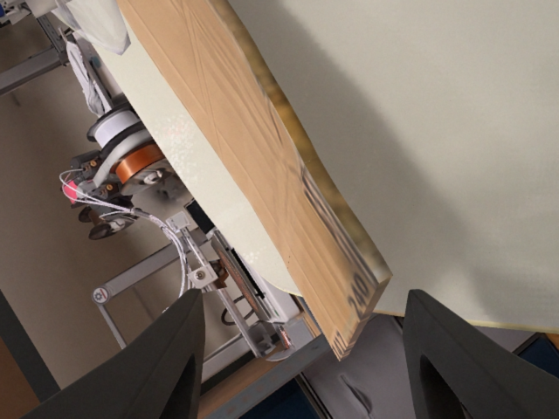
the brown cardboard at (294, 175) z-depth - 124 millimeters.
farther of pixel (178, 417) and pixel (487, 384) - Pixel (178, 417).
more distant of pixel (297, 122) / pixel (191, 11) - Pixel (191, 11).
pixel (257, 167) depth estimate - 170 millimeters.
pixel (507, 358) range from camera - 80 millimeters.
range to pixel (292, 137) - 112 millimeters.
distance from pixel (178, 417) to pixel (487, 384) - 59 millimeters.
